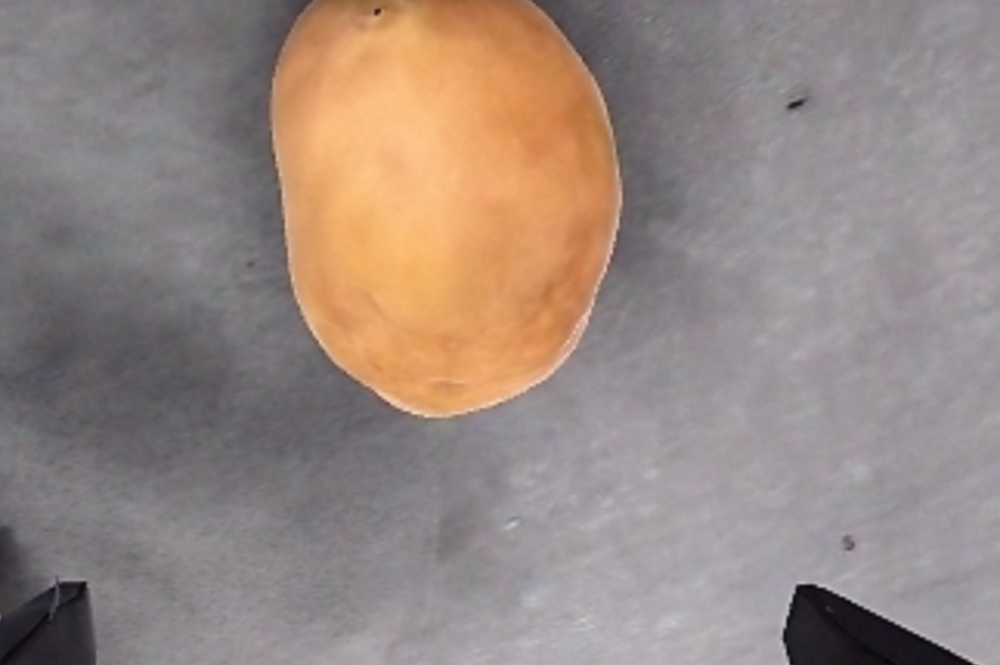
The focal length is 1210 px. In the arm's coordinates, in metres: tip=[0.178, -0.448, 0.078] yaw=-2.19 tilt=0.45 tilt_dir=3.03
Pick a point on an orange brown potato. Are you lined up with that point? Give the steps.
Orange brown potato: pixel (382, 75)
Spot straight below the gripper: (309, 135)
Error right in the picture: about 0.012 m
Error up in the picture: about 0.011 m
Picture right, in the arm's axes = (cos(yaw), sin(yaw)) = (cos(-2.19), sin(-2.19)) = (-0.580, -0.814)
Picture up, in the arm's axes = (-sin(yaw), cos(yaw)) = (0.814, -0.580)
Move = error right * picture right + error up * picture up = 0.012 * (-0.580, -0.814) + 0.011 * (0.814, -0.580) = (0.002, -0.016) m
Target = tip + move = (0.178, -0.448) + (0.002, -0.016) = (0.180, -0.464) m
Distance to move = sqrt(0.002^2 + (-0.016)^2) = 0.016 m
Lined up (within 0.02 m)? 0.016 < 0.02, so yes
